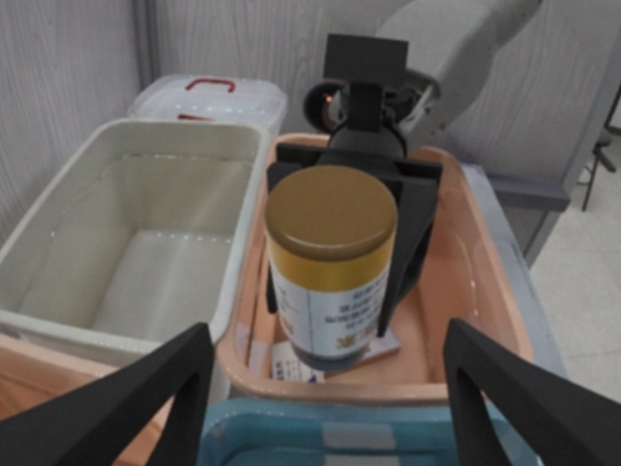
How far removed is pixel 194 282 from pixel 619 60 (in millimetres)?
887

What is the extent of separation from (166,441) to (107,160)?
0.47m

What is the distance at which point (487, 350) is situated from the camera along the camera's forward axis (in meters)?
0.08

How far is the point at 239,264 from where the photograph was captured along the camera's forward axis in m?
0.31

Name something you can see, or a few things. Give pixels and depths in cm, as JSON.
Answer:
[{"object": "medicine bottle", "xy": [326, 239], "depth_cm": 13.4}]

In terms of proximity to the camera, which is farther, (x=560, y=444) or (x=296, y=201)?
(x=296, y=201)

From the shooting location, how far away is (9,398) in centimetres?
27.3

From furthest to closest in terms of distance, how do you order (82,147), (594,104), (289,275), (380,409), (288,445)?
(594,104)
(82,147)
(288,445)
(380,409)
(289,275)

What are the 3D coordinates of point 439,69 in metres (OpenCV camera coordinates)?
(0.107, -0.136, 0.303)

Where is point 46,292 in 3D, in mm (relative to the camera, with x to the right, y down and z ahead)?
(-270, 63, 349)

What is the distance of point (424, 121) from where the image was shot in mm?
316

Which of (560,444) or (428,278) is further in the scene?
(428,278)

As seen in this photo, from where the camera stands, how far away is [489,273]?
1.078 ft

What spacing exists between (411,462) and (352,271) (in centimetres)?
21.0

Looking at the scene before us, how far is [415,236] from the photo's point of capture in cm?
19.3

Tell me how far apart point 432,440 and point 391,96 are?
0.867 ft

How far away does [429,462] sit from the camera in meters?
0.26

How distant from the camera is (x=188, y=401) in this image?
9.9 centimetres
